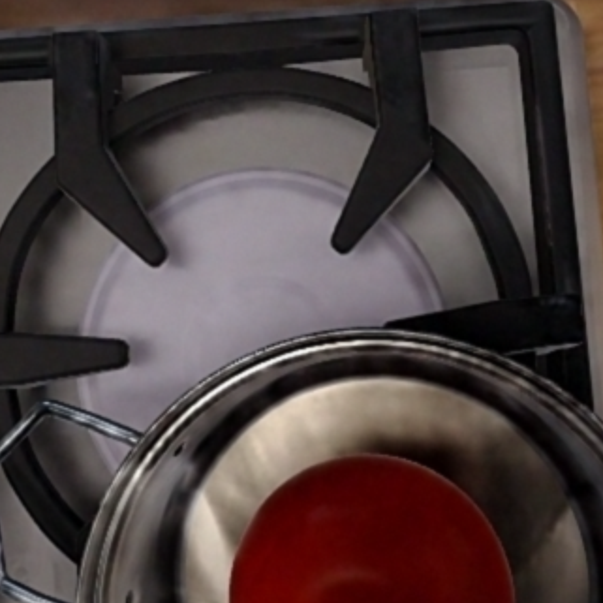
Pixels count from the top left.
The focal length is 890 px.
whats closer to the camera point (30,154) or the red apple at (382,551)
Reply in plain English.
The nearer one is the red apple at (382,551).

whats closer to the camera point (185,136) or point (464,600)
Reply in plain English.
The nearer one is point (464,600).

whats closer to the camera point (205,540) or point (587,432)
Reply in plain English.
The nearer one is point (587,432).

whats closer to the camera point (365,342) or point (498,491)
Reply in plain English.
The nearer one is point (365,342).

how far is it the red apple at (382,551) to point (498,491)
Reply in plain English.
About 4.4 cm, straight-line.

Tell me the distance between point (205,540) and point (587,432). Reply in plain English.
Close to 7.7 cm.

